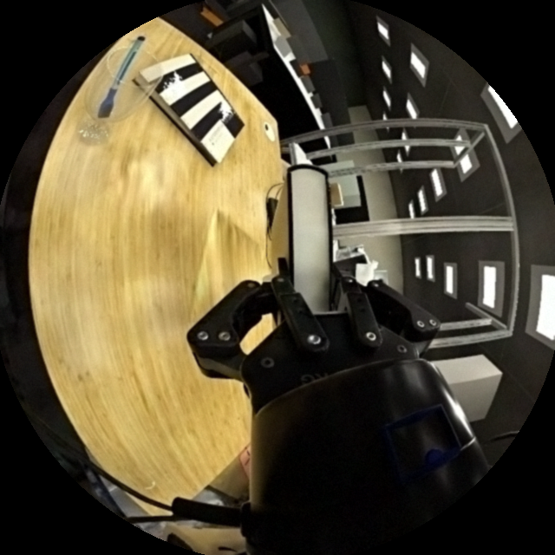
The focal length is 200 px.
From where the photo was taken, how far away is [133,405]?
7.76 inches

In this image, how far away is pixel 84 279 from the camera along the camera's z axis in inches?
6.50

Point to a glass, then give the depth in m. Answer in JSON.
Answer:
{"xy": [125, 114], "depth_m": 0.120}

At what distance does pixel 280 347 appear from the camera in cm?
8.0

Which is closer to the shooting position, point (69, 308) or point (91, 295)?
point (69, 308)

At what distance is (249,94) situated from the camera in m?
0.519

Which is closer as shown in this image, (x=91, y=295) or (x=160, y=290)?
(x=91, y=295)

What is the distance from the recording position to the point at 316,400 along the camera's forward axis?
3.9 cm

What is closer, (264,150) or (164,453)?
(164,453)

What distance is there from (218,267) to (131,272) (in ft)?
0.637

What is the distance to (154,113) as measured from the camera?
0.227 m

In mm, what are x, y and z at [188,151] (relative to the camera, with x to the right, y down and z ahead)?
(-182, -258, 318)

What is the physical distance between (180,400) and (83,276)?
262mm

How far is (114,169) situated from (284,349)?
1.075ft

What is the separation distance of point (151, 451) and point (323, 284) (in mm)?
386

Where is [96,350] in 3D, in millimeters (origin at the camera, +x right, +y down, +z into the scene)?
(-237, 96, 169)

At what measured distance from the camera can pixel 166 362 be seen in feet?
0.887

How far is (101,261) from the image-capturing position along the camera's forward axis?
0.188m
